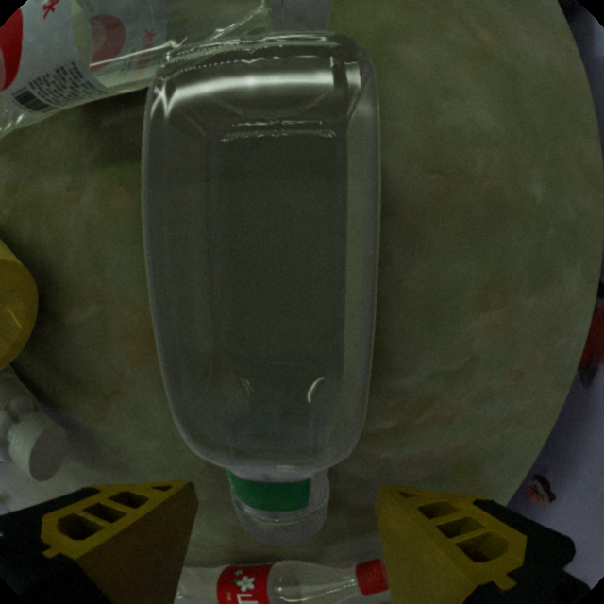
<question>Specify the displacement of the fingertips to point column 424, row 171, resolved along the gripper's left-right, up-down and forward-back axes. (Unit: centimeters) Tell me briefly.</question>
<answer>Travel 5.4 centimeters right, 11.9 centimeters up and 2.4 centimeters forward.</answer>
<question>Do I correct left or right to get aligned with point column 484, row 427? Tell me briefly.</question>
<answer>Right, as far as I can tell.</answer>
<question>How much farther forward along the gripper's pointing direction is point column 484, row 427 than the fingertips (centimeters)? Tell me briefly.</question>
<answer>4.3 centimeters in the pointing direction.</answer>
